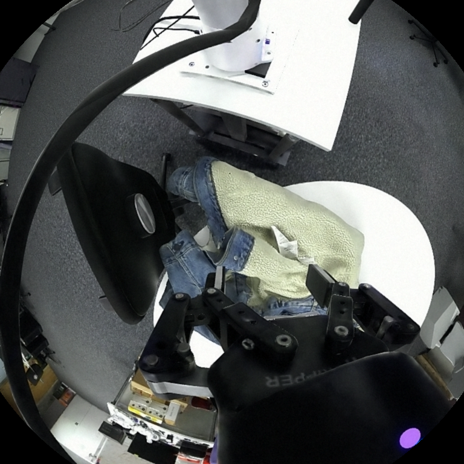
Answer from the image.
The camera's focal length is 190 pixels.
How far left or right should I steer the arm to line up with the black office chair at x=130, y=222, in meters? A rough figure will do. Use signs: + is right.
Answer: -0.26
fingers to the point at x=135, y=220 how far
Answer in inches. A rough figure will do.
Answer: 14
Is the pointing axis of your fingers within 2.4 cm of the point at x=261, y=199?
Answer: No.
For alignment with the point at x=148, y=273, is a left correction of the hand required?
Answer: Yes.
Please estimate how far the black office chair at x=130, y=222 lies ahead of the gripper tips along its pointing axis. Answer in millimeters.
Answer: 252
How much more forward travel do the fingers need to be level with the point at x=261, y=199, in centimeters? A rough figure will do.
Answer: 24
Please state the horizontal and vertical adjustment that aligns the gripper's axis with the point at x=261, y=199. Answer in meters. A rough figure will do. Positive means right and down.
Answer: (0.04, -0.04)
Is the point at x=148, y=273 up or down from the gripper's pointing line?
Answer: down
